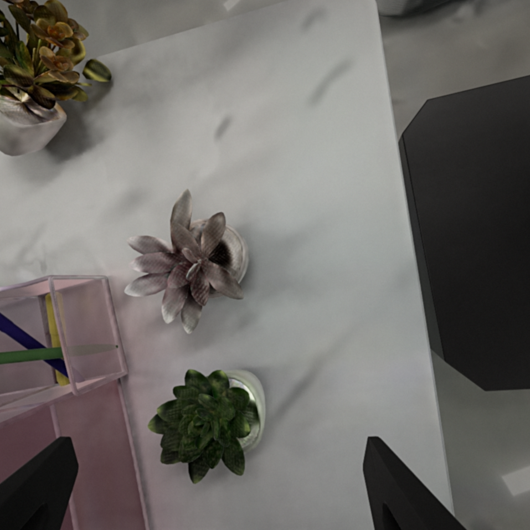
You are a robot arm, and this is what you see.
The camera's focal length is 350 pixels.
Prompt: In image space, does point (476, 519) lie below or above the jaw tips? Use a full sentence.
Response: Point (476, 519) appears below the jaw tips in the frame.

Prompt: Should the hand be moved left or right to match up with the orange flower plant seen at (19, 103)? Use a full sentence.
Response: The orange flower plant seen at (19, 103) is positioned to the gripper's left.

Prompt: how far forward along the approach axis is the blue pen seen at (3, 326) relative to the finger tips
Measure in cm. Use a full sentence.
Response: Along where the gripper points, the separation between its tips and the blue pen seen at (3, 326) is 16.0 centimetres.

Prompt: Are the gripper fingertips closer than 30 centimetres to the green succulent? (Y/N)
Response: Y

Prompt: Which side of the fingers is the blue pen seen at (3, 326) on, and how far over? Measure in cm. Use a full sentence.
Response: To be in line with the blue pen seen at (3, 326), the fingertips should slide 18.8 centimetres left.

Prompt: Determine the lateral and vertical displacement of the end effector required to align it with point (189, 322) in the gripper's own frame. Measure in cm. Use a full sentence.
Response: To center point (189, 322) on the tool axis, the gripper moves 3.8 centimetres left and 6.0 centimetres down.

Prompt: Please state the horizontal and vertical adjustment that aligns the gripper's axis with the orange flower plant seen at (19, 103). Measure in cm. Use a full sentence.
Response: In the gripper's own frame, pointing the fingers straight at the orange flower plant seen at (19, 103) calls for a shift of 20.3 centimetres left and 9.2 centimetres up.

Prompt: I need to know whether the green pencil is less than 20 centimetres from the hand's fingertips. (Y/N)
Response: N

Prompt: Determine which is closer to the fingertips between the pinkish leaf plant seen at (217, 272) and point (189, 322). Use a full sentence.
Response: The hand is nearer to either the pinkish leaf plant seen at (217, 272) or point (189, 322), and that one is the pinkish leaf plant seen at (217, 272).

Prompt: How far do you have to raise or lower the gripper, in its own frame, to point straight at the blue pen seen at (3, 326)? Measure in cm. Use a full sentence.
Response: For the arm to point straight at the blue pen seen at (3, 326), its up/down shift in the end effector's frame is 7.1 centimetres down.

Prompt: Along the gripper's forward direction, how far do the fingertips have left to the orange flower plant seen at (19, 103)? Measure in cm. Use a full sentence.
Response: The axial distance from the jaws to the orange flower plant seen at (19, 103) is 27.2 centimetres.

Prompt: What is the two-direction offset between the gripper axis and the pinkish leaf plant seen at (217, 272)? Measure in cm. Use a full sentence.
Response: The in-plane displacement from the gripper axis to the pinkish leaf plant seen at (217, 272) amounts to 1.4 centimetres left and 1.4 centimetres down.

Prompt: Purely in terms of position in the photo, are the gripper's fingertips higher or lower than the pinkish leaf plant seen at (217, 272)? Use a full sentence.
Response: The gripper's fingertips are lower in the photo.

